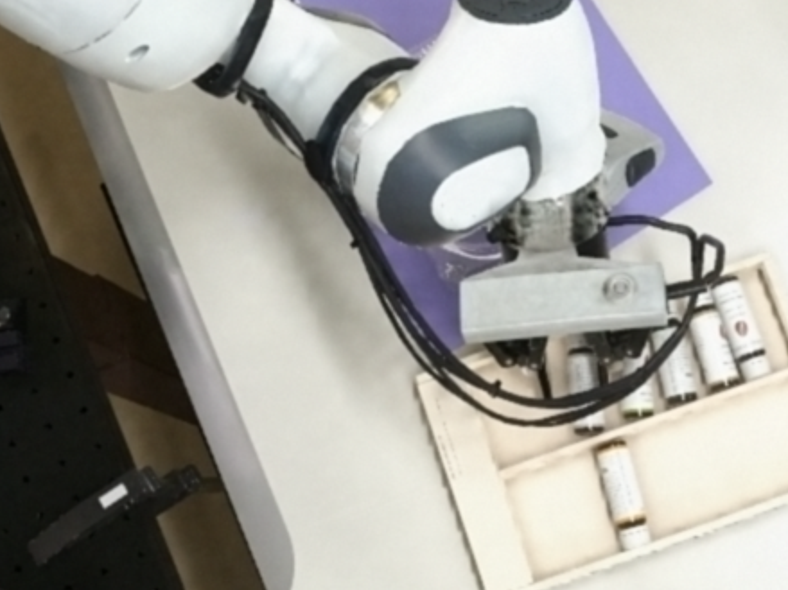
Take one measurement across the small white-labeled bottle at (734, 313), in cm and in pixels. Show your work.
Actual size ≈ 6.3 cm
Opposite edges: (722, 280), (752, 358)
Apparent size = √((752 − 722)² + (358 − 280)²) = 84 px
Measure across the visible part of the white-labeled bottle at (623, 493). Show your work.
Actual size ≈ 6.3 cm
Opposite edges: (610, 443), (632, 526)
Apparent size = √((632 − 610)² + (526 − 443)²) = 86 px
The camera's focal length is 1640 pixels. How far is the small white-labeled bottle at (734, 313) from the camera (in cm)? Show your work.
Depth = focal length × actual size ÷ apparent size = 1640 × 6.3 ÷ 84 = 123.0 cm
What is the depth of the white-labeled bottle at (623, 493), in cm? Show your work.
Depth = focal length × actual size ÷ apparent size = 1640 × 6.3 ÷ 86 = 120.1 cm
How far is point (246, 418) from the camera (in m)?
1.267
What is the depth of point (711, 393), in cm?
123.3
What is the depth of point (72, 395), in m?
1.246
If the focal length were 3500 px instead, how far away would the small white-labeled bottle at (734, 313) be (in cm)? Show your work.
Depth = focal length × actual size ÷ apparent size = 3500 × 6.3 ÷ 84 = 262.5 cm
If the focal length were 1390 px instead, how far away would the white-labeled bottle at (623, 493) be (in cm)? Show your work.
Depth = focal length × actual size ÷ apparent size = 1390 × 6.3 ÷ 86 = 101.8 cm
